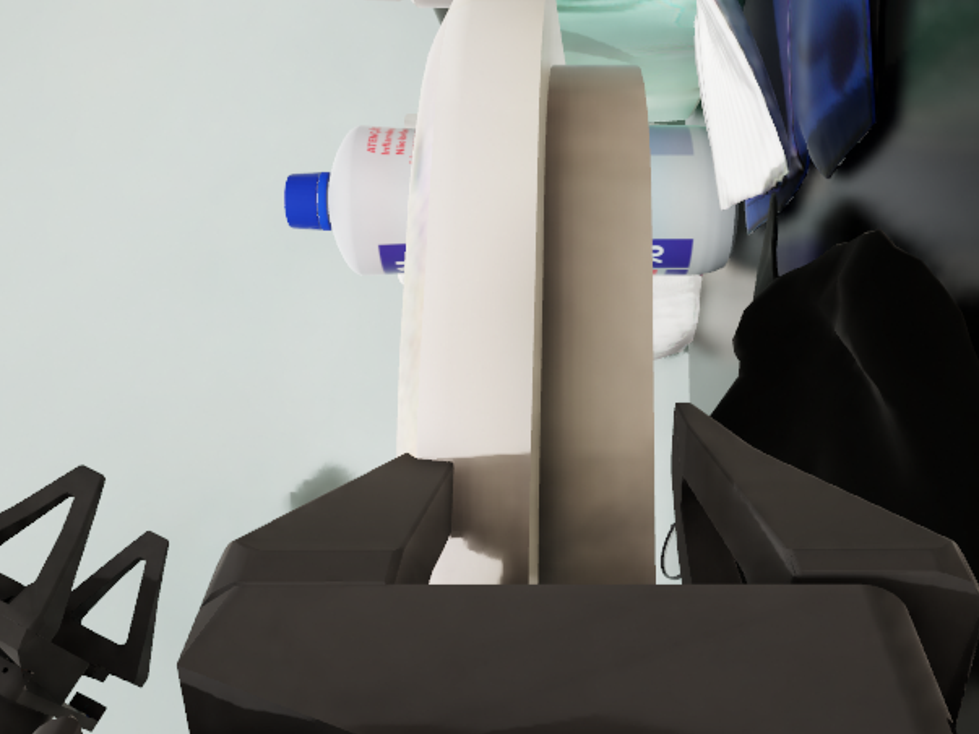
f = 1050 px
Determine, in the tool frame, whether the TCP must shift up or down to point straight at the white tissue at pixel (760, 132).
The gripper should go down.
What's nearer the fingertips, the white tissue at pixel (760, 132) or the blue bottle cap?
The white tissue — that one's closer.
